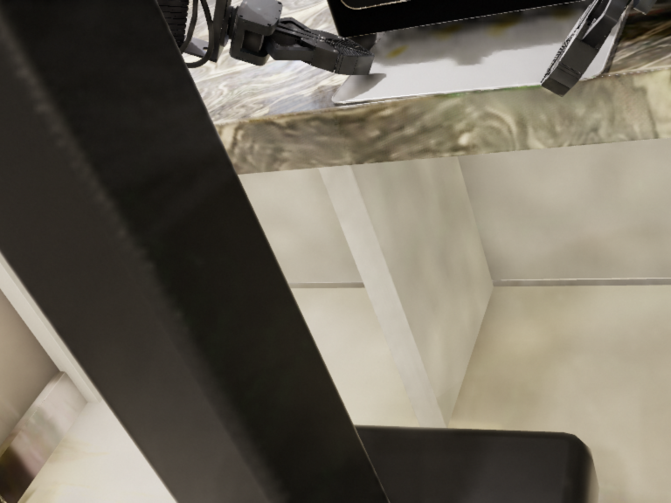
the point at (517, 203) observed depth = 1.81 meters
camera-to-point at (432, 156) distance = 0.98 meters
3D distance between the point at (481, 482) and the point at (541, 251) = 0.75 meters
depth at the point at (481, 482) = 1.27 meters
deeper object, the point at (107, 86) vs the point at (570, 195) = The point at (570, 195)
